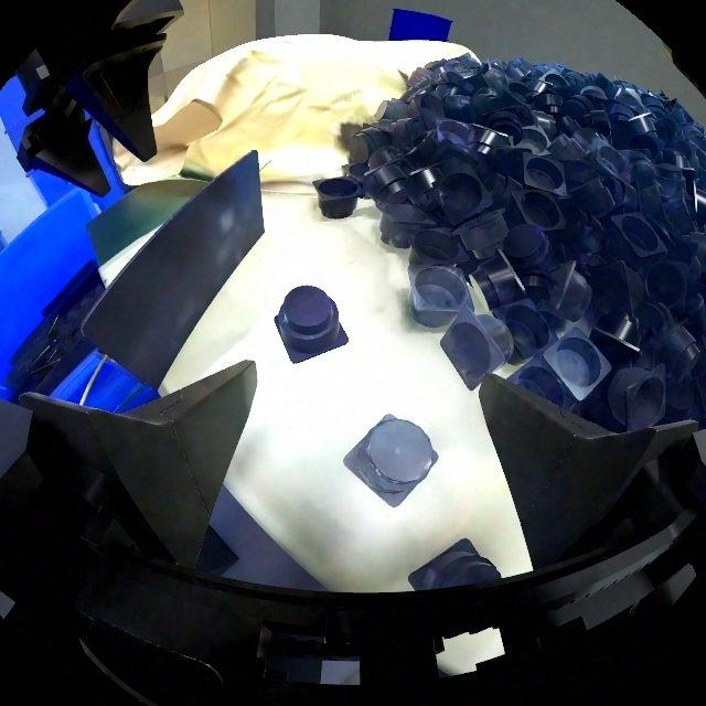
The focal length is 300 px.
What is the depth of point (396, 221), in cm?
22.4
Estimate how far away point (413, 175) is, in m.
0.230
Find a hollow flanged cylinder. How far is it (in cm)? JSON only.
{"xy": [480, 356], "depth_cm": 20.1}
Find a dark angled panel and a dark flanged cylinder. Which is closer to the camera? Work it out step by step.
Dark angled panel: at (138, 348), depth ≈ 15.3 cm
Dark flanged cylinder: at (302, 328), depth ≈ 18.3 cm
Depths: 15.3 < 18.3
Answer: dark angled panel
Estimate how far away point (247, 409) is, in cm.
9.9
